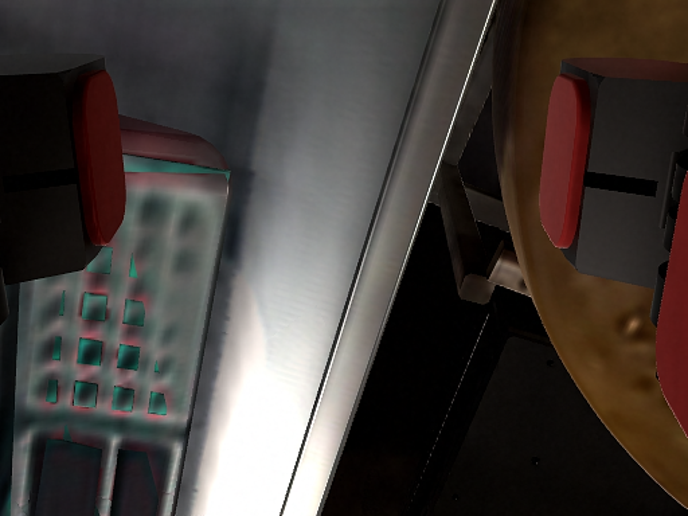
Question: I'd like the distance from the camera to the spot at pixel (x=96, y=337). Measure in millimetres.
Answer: 299

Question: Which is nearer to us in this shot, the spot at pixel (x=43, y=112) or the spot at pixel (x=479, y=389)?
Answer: spot at pixel (x=43, y=112)

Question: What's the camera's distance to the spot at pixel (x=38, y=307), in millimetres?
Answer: 280

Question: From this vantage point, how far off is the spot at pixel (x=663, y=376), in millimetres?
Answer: 92

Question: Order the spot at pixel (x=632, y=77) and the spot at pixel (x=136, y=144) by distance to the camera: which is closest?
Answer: spot at pixel (x=632, y=77)

